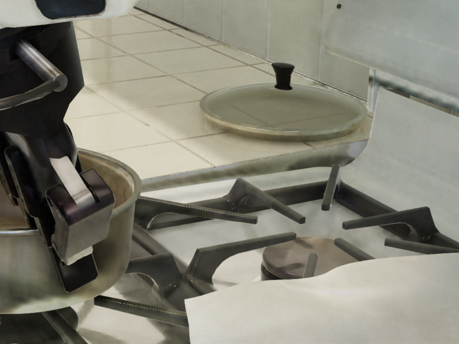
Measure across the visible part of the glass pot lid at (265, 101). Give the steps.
True size ≈ 16.9 cm
Opposite edges: (201, 98), (365, 106)
Size in pixels = √((365 − 201)² + (106 − 98)²) = 164 px
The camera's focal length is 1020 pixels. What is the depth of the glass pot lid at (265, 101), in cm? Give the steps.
Distance = focal length × true size ÷ size in pixels = 1020 × 16.9 ÷ 164 = 105.1 cm
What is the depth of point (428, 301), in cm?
64.8
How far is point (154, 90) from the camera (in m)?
1.146
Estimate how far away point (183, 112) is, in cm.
106.7
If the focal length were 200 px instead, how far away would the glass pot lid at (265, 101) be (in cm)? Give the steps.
Distance = focal length × true size ÷ size in pixels = 200 × 16.9 ÷ 164 = 20.6 cm
